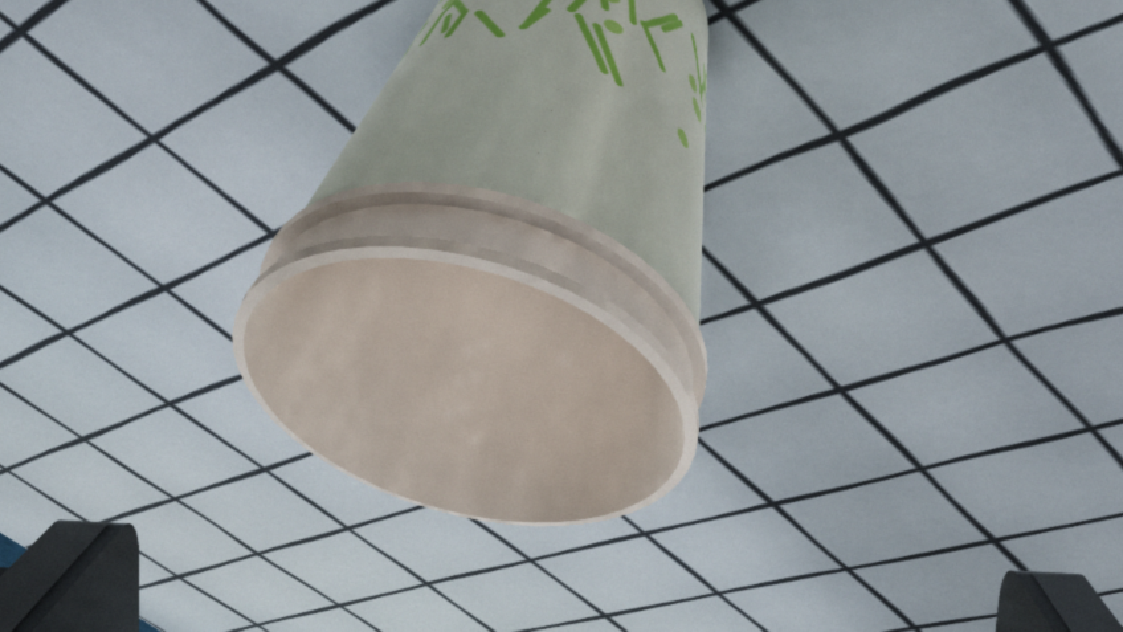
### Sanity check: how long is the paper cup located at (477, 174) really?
0.101 m

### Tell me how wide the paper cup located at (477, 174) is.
0.066 m

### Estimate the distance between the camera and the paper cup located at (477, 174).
0.212 m

